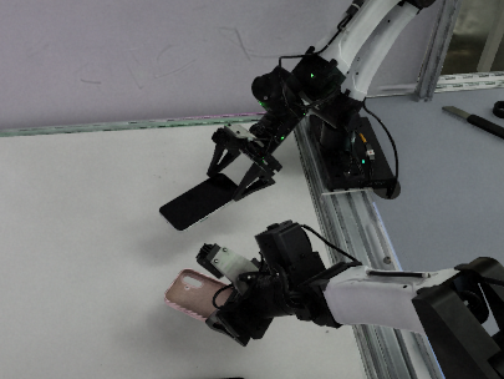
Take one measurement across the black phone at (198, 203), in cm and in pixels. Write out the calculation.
Real size ~ 14.7 cm
Edge pixels: (167, 223), (233, 182)
Size in pixels = sqrt((233 - 167)**2 + (223 - 182)**2) = 78 px
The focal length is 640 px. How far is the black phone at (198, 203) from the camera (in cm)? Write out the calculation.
Distance from the camera = focal length * real size / size in pixels = 640 * 14.7 / 78 = 120.6 cm
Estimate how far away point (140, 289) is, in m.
1.13
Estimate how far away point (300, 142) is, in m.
1.40
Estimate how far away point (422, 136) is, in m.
1.38
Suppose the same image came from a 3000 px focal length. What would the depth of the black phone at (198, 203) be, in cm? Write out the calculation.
Distance from the camera = focal length * real size / size in pixels = 3000 * 14.7 / 78 = 565.4 cm
